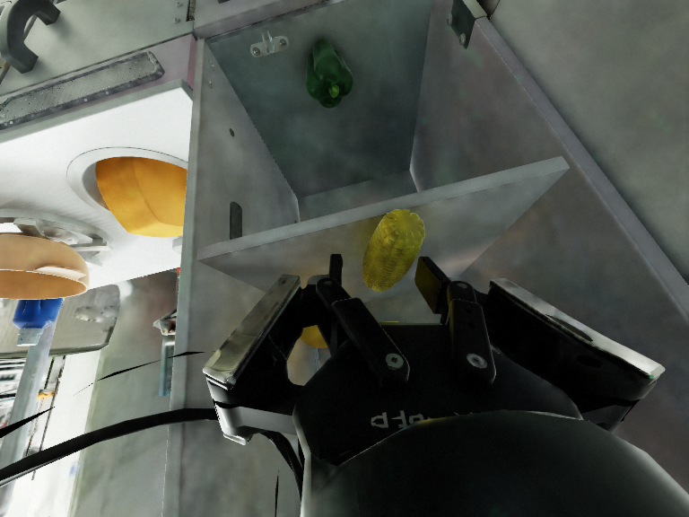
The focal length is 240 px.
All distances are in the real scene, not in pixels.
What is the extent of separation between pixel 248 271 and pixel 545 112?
23.2cm

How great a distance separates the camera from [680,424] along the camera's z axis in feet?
0.381

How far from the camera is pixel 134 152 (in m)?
0.249

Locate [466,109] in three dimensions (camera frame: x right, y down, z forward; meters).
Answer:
(0.119, -0.145, 0.235)

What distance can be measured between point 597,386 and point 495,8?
263 millimetres

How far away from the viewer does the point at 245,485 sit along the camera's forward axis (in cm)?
15.6

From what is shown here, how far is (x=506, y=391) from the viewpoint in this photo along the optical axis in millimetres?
71

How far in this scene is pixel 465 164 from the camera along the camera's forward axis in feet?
0.857

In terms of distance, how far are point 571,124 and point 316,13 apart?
9.96 inches

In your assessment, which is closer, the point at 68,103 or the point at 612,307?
the point at 612,307

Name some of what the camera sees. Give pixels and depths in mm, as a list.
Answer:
- yellow corn cob (385, 271): 152 mm
- green pepper (327, 87): 254 mm
- sink bowl (84, 170): 258 mm

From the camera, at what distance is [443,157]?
31.1cm

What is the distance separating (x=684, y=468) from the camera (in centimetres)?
11.9

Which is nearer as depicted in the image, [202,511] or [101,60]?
[202,511]

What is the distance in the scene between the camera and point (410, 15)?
0.257 meters

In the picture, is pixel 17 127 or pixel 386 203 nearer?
pixel 386 203

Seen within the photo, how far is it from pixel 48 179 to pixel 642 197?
0.496 m

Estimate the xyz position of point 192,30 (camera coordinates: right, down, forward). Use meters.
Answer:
(-0.154, -0.230, 0.243)
